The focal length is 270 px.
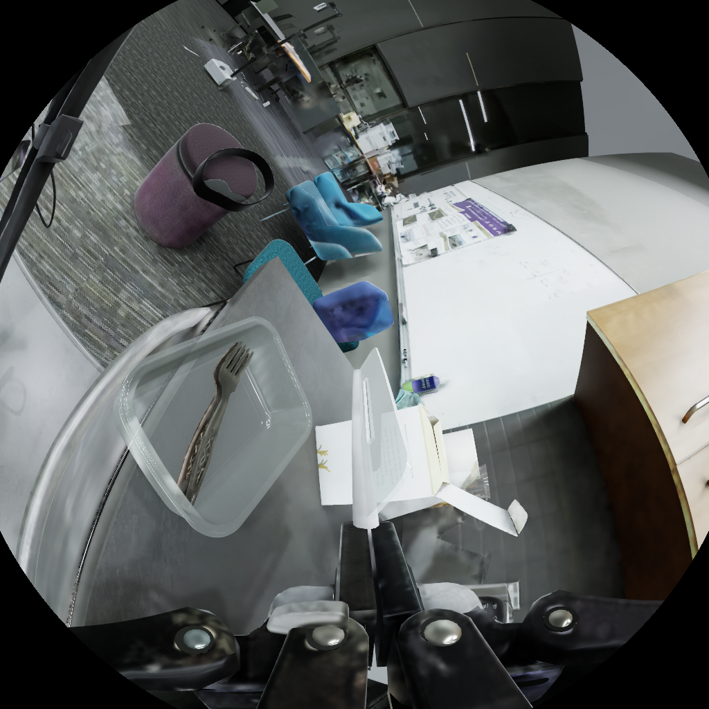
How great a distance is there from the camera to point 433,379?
992mm

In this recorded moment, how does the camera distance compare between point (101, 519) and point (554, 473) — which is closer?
point (101, 519)

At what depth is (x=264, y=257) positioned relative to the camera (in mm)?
1078

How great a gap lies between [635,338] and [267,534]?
2.087ft

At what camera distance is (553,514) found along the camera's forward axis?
415 mm

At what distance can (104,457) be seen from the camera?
182 millimetres

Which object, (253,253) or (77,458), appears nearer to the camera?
(77,458)

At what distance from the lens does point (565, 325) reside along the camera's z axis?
89.8 centimetres

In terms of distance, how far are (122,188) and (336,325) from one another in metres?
1.28

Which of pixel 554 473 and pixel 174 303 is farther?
pixel 174 303

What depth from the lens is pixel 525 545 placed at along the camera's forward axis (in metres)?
0.40

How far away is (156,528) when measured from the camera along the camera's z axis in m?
0.14

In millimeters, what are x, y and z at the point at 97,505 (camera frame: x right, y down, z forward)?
(-211, 124, 127)

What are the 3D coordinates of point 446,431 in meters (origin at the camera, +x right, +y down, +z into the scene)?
(0.257, 0.217, 0.716)

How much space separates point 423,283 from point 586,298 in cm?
97.0

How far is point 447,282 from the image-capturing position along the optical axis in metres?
1.51

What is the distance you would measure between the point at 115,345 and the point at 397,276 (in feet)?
5.38
